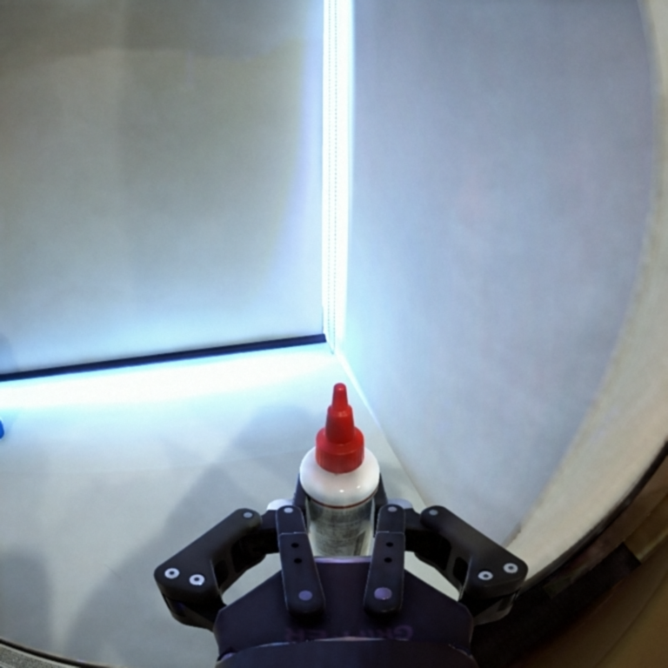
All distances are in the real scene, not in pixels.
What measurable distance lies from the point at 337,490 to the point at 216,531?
0.058 metres

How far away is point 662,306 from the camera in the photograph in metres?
0.105

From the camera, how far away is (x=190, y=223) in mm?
393

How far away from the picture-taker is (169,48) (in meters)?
0.267

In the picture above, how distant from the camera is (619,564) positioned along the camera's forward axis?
0.656m

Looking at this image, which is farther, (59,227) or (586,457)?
(59,227)

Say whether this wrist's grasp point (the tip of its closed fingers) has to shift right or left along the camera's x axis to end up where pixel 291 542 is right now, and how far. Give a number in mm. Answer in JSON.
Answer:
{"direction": "left", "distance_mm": 19}

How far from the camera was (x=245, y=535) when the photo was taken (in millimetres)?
121

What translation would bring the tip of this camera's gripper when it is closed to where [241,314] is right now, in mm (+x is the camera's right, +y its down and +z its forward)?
(-143, -119, 299)

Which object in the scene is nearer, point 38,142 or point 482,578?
point 482,578

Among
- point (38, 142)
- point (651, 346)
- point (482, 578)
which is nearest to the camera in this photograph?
point (482, 578)

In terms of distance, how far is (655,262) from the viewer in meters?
0.086

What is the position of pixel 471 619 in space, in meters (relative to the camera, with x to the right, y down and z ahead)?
(0.044, 0.091, 0.069)

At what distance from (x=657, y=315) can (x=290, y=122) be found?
43.8 cm

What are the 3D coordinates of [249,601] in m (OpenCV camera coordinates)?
(-0.028, 0.088, 0.079)

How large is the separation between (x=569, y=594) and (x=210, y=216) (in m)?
1.436

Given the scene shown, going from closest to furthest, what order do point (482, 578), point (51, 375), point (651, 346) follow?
point (482, 578)
point (651, 346)
point (51, 375)

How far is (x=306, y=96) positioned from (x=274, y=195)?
0.487 feet

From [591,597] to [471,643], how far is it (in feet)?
1.566

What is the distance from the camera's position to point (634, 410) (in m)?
0.152

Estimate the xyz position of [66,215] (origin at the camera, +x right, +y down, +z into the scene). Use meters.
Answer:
(-0.374, -0.166, 0.325)

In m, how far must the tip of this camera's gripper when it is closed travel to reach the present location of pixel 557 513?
0.181

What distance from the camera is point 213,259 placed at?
42.6 centimetres

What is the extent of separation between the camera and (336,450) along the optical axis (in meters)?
0.138

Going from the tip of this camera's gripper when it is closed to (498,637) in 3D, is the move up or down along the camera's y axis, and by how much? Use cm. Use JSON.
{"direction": "down", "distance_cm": 82.0}

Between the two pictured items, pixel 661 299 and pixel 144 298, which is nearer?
pixel 661 299

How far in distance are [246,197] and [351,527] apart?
399 mm
